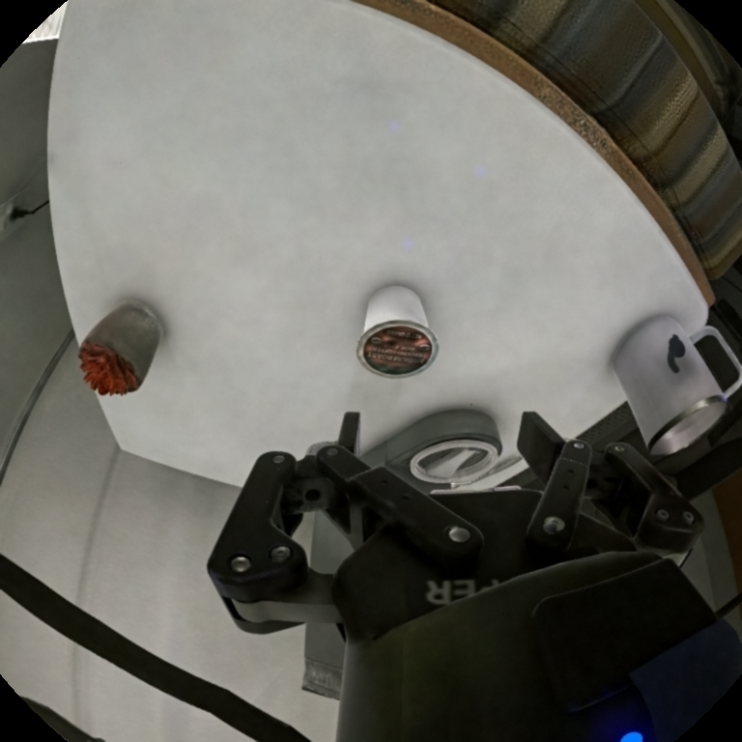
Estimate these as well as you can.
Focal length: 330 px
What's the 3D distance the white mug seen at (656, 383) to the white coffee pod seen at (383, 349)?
226 mm

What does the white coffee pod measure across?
46 mm

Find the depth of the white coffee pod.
196 mm

